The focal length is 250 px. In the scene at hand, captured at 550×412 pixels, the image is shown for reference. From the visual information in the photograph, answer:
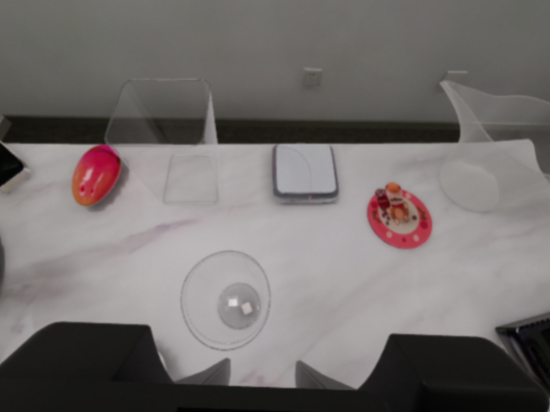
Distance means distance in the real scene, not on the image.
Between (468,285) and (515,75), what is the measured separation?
1349 mm

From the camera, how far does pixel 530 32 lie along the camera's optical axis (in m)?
1.015

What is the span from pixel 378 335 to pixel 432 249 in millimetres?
170

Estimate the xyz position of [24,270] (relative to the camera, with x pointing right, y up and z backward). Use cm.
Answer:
(-39.0, -10.0, -38.4)

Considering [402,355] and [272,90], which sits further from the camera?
[272,90]

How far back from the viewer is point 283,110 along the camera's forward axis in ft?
4.450

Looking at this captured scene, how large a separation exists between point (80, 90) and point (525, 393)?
1.660 metres

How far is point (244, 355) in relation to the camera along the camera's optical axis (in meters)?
0.351

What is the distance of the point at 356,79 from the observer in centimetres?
119.1

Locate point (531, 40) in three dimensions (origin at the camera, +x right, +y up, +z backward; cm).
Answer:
(104.7, 67.9, -104.4)

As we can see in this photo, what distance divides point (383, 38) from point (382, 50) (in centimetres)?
5.2

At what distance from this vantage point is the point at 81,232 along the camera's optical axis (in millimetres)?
413

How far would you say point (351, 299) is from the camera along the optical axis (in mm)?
389

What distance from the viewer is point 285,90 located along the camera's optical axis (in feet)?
4.065

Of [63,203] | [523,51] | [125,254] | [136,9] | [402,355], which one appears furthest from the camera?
[523,51]

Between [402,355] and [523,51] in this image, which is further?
[523,51]

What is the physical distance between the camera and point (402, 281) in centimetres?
40.4

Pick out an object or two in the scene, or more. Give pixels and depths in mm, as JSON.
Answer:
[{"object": "red round coaster", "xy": [391, 211], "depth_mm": 452}, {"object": "measuring cup", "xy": [524, 140], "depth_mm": 436}, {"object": "clear round drinking glass", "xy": [220, 298], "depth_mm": 376}, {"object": "clear square container", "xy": [153, 114], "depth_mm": 392}]
